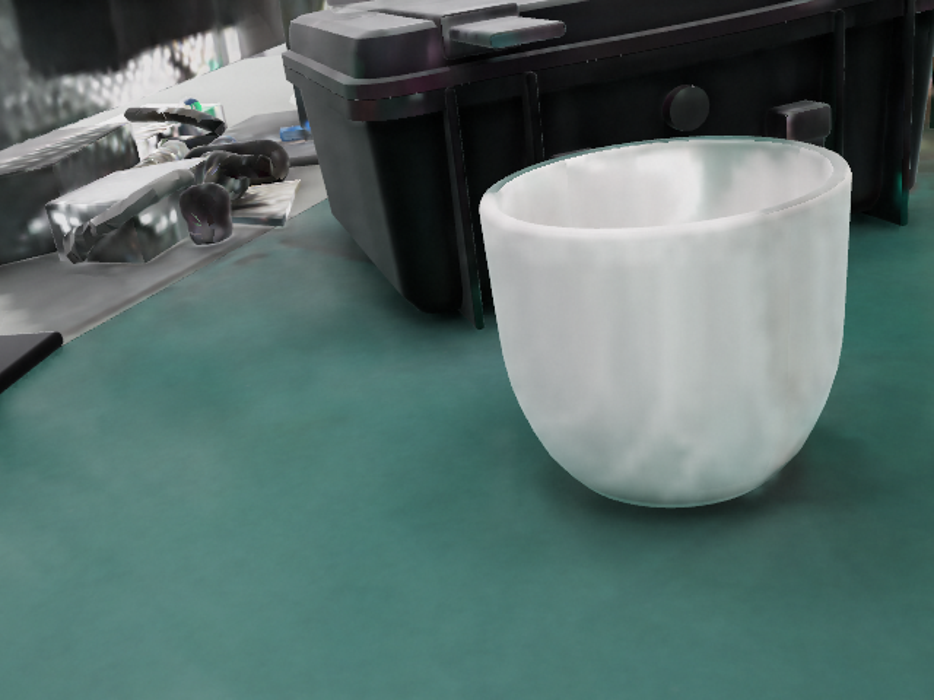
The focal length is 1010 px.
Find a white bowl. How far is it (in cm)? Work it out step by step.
Position in the image: (623, 321)
Endpoints: (498, 321), (843, 321)
Size in pixels = 843 - 498 = 345 px
Real size ≈ 8.6 cm
Distance = focal length * real size / size in pixels = 1010 * 8.6 / 345 = 25.2 cm
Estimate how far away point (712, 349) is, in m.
0.239
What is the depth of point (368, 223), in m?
0.469
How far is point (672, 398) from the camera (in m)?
0.246
